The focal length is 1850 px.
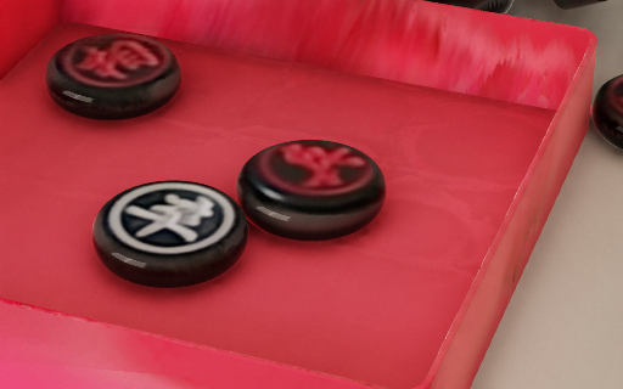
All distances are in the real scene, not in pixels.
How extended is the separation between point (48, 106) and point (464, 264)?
158 millimetres

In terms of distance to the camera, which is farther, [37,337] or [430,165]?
[430,165]

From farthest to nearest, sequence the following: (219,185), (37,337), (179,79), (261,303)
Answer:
(179,79)
(219,185)
(261,303)
(37,337)

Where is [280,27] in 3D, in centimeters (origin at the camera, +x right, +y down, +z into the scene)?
(-1.1, -5.7, 63.1)

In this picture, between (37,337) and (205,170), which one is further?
(205,170)

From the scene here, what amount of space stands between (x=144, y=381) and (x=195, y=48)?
0.670 feet

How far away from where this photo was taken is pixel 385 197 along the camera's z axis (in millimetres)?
553

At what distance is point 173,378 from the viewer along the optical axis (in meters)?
0.461

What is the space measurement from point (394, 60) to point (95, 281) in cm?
14.7

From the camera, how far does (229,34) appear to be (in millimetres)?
640

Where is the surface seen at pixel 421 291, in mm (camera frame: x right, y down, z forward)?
(31, 27, 526)

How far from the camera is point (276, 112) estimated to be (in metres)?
0.608

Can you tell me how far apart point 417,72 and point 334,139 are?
46mm

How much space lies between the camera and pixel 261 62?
0.636m

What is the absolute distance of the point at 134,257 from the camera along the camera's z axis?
20.43 inches

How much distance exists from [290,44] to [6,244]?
139 millimetres

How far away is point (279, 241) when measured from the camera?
54.6cm

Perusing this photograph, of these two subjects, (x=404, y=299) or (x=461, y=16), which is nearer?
(x=404, y=299)

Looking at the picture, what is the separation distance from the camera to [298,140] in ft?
1.872

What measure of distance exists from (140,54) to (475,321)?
7.32 inches

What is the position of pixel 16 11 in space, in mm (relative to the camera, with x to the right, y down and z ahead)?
(-100, -62, 625)

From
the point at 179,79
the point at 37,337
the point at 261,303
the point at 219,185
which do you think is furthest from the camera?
the point at 179,79

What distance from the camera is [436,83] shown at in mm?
621
